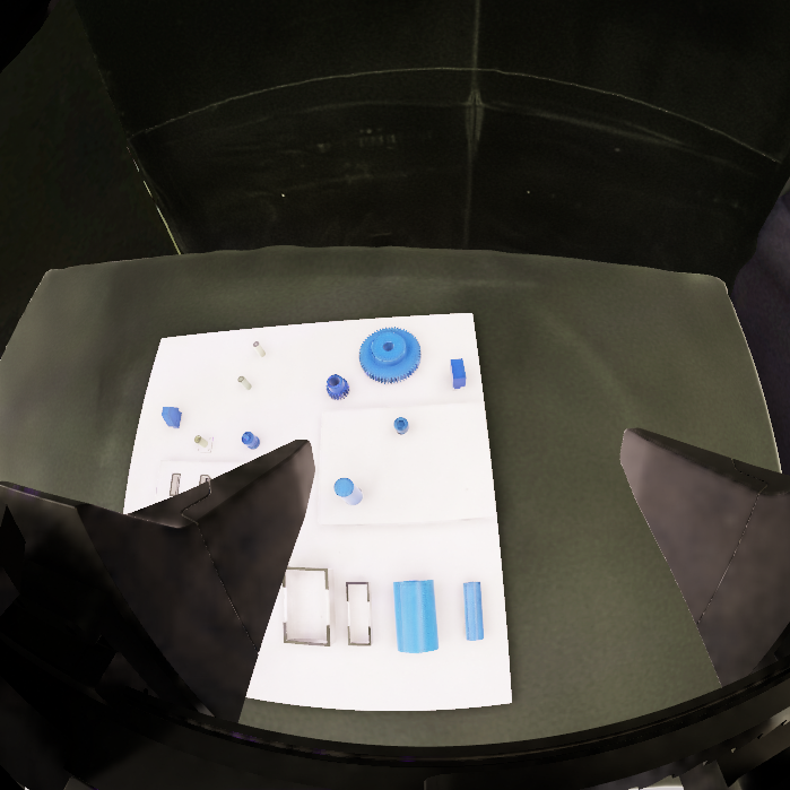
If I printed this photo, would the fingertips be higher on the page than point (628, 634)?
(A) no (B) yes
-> B
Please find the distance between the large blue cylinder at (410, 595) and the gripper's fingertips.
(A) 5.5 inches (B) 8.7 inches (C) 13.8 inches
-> B
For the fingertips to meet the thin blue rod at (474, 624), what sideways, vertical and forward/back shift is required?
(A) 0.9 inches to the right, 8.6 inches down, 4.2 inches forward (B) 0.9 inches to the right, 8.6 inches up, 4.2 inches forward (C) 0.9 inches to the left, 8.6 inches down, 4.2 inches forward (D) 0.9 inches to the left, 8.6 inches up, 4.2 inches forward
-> A
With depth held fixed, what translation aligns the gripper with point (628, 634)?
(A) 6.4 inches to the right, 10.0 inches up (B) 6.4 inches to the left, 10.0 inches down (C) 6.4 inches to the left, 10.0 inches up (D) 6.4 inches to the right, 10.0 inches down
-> D
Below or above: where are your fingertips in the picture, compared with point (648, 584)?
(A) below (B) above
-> B
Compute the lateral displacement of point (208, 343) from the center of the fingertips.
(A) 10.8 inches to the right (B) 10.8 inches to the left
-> B
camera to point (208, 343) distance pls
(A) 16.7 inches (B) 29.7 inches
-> A
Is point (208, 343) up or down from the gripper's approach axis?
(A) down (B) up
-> A
